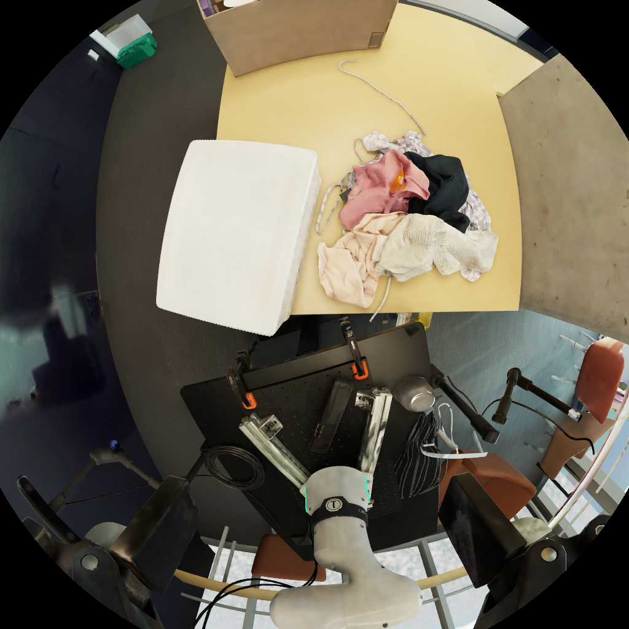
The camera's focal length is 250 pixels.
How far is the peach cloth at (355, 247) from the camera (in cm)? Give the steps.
Actual size ≈ 21.0 cm
Opposite edges: (335, 299), (369, 213)
Apparent size = sqrt((369 - 335)^2 + (299 - 213)^2) = 92 px
Distance from the camera = focal length * actual size / apparent size = 250 * 21.0 / 92 = 57.1 cm
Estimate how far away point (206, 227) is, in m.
0.425
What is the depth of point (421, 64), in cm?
44.2
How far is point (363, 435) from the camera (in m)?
0.535
